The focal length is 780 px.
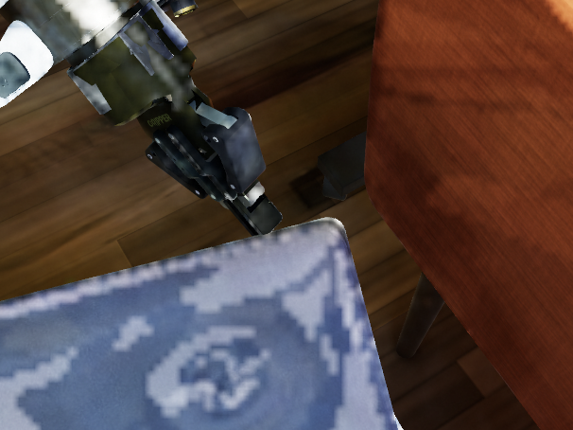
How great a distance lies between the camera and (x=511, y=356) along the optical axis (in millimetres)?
701

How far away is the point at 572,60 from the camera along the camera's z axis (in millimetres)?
432

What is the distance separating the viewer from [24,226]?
1.132m

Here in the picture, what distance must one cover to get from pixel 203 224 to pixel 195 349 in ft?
2.065

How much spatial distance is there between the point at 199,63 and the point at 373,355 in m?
0.875

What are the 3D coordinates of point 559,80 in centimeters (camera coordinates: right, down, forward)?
(15.8, -7.7, 45.1)

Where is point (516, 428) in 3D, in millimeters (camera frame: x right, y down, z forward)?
(287, 266, 983)

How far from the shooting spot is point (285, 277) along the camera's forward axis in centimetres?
54.3

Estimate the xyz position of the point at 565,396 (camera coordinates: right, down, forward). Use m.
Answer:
(0.227, 0.147, 0.639)

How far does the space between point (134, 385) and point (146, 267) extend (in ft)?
0.278

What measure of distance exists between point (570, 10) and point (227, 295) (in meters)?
0.278

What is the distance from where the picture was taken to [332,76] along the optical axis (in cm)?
128.9

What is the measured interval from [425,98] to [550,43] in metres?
0.172

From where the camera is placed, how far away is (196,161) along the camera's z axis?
1.742 feet

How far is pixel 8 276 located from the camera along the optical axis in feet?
3.578

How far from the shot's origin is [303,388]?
504 millimetres

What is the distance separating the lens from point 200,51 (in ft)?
4.317
